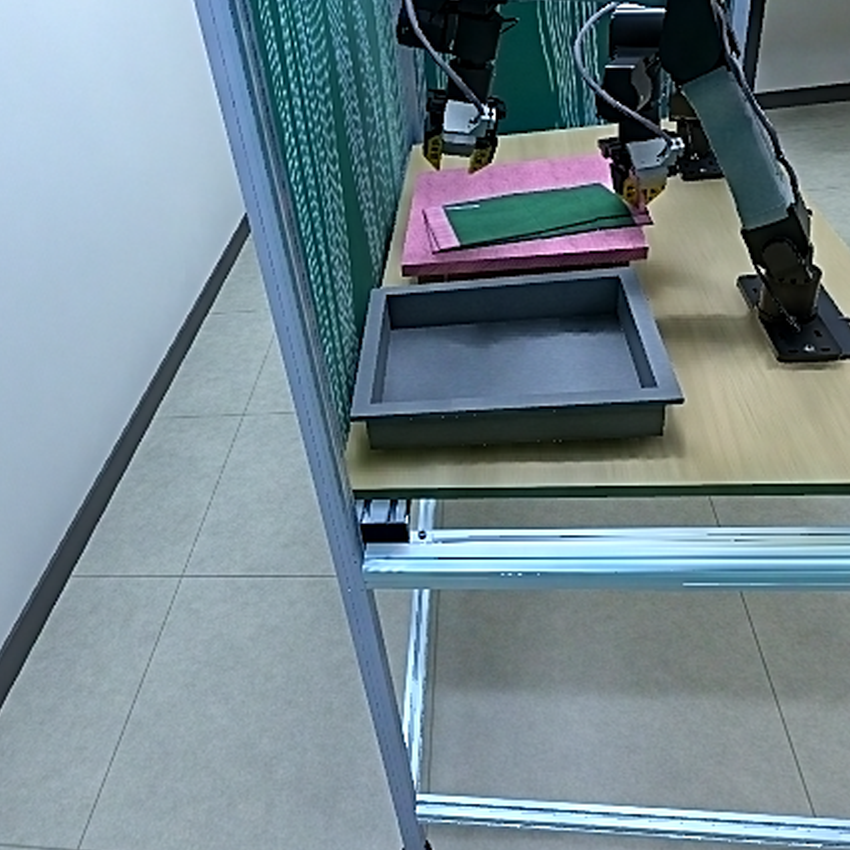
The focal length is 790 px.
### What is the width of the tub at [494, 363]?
0.36 m wide.

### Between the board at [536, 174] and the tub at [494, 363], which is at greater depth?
The board is more distant.

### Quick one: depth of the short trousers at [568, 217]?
It's roughly 1.18 m from the lens.

